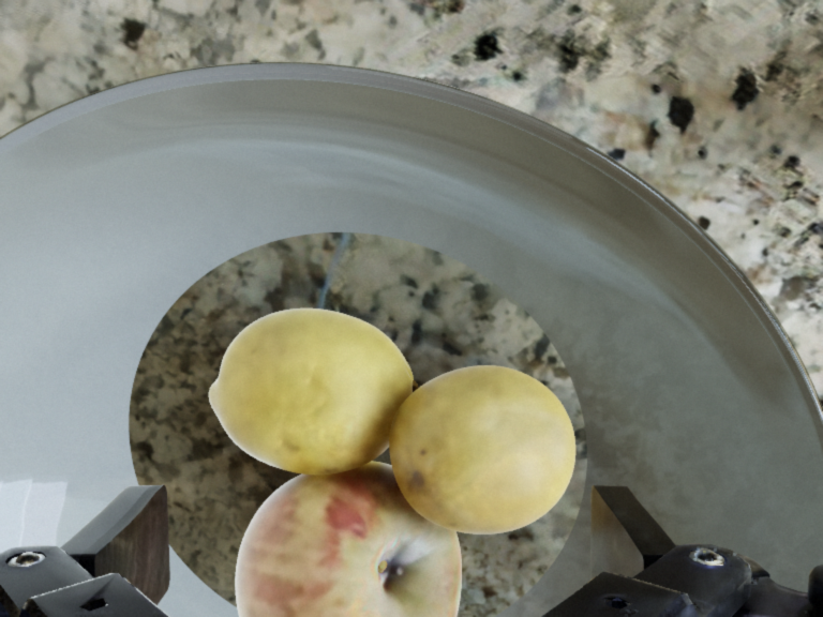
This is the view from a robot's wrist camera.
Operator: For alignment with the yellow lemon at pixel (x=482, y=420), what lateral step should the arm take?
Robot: right by 1.1 inches
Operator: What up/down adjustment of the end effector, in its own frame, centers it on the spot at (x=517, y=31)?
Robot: up by 5.1 inches
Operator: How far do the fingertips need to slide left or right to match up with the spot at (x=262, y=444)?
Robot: left by 1.7 inches
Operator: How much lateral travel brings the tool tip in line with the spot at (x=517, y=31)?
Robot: right by 1.7 inches
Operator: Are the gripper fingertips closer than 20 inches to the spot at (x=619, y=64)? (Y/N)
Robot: Y
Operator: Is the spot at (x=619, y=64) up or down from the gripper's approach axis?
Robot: up
